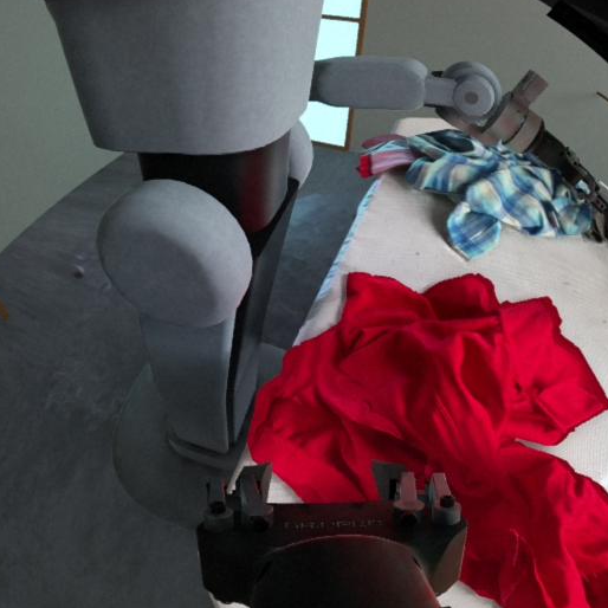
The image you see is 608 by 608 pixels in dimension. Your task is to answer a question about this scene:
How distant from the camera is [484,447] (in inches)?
11.61

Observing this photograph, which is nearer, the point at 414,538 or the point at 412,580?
the point at 412,580

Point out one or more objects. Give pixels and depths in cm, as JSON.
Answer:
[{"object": "pink cloth", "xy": [400, 157], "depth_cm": 64.5}]

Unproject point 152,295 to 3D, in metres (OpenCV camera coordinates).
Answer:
(-0.132, -0.009, 0.299)

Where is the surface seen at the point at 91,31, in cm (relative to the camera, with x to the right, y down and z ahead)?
(-14.4, -18.8, 17.2)

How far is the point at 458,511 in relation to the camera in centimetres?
9.9

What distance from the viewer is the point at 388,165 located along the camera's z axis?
2.106 ft

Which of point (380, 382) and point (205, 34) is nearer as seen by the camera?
point (205, 34)

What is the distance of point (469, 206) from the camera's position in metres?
0.538

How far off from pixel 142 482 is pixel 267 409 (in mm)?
625

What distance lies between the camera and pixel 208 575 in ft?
0.307

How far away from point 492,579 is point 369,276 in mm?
359

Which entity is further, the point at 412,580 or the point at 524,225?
the point at 524,225

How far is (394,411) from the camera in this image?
31.9 cm

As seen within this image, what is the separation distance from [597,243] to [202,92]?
29.27 inches

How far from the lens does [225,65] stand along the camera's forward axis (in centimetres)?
19.3

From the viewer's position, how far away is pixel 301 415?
32.0 cm

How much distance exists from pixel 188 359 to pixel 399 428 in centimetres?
26.8
